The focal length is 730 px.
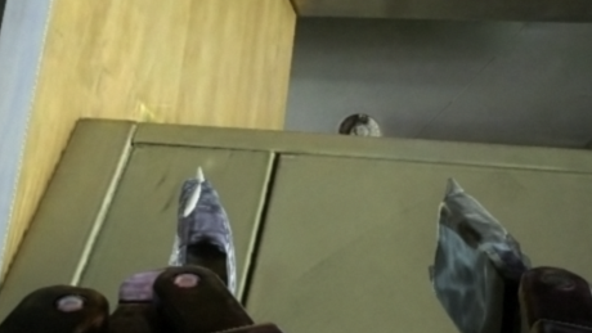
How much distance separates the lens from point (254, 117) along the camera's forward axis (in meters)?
0.857

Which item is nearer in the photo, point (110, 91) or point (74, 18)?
point (74, 18)

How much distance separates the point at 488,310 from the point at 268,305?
0.677ft

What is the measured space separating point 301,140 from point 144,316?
283mm

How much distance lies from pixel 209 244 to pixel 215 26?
567 millimetres

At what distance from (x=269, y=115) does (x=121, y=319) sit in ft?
2.706

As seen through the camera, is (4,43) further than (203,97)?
No

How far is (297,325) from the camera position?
331 millimetres

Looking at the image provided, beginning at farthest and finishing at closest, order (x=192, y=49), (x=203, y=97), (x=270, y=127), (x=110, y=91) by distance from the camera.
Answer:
(x=270, y=127) → (x=203, y=97) → (x=192, y=49) → (x=110, y=91)

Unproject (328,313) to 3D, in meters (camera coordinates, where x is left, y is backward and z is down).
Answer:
(-0.015, -0.333, 0.067)

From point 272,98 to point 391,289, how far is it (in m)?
0.629

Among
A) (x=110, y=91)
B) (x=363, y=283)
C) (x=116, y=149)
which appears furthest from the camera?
(x=110, y=91)

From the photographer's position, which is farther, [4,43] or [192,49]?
[192,49]

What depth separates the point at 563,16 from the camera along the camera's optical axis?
972 millimetres

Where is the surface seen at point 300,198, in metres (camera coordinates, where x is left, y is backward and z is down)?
(-0.002, -0.374, 0.017)

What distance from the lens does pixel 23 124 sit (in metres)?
0.374

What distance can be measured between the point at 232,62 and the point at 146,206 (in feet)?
1.273

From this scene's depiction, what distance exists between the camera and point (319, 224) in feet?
1.191

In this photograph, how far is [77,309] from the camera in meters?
0.110

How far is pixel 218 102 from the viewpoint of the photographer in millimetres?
708

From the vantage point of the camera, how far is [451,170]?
375 mm

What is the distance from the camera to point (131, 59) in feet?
1.635

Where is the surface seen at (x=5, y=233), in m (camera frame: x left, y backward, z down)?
(0.148, -0.362, 0.034)
